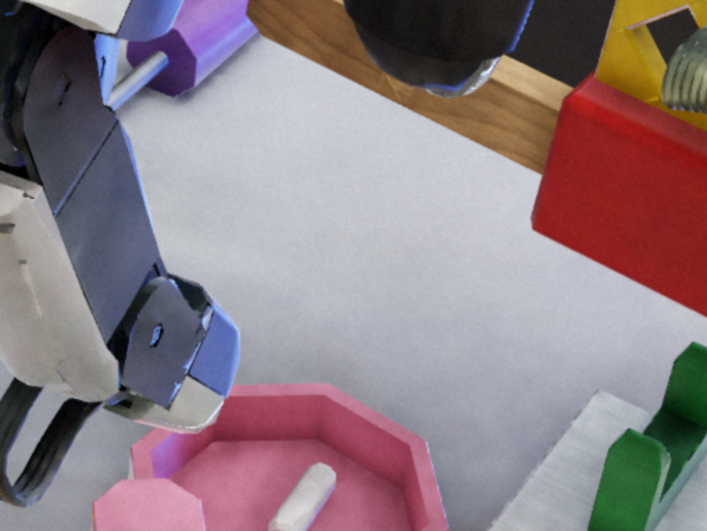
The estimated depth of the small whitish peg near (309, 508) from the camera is 420 mm.
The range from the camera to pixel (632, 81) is 373 mm.
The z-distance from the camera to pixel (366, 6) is 346 mm.
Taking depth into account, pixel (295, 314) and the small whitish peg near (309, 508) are 67 mm apart.
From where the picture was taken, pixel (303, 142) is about 525 mm away.
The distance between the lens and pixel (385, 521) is 427 mm.
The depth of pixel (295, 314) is 477 mm.
